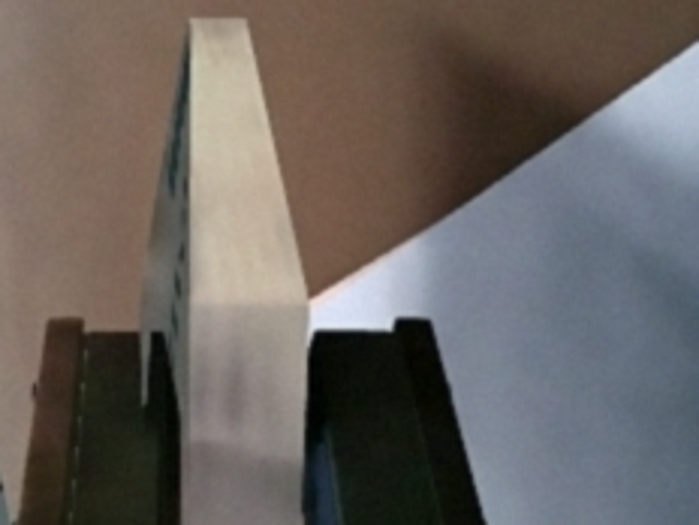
The surface at x=109, y=342 lies at a distance from the surface at x=317, y=414 of about 3 centimeters.
From where the picture was taken, the surface at x=531, y=333 is about 30 centimeters away.
Out of the surface at x=543, y=107 and the surface at x=122, y=64, the one further from the camera is the surface at x=122, y=64.
